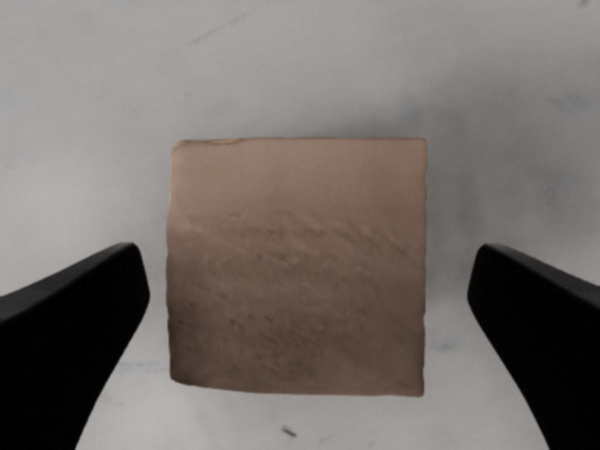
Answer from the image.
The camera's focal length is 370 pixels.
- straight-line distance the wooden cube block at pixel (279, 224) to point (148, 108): 9.4 cm
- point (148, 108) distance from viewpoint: 14.4 cm
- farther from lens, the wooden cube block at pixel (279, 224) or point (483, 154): point (483, 154)
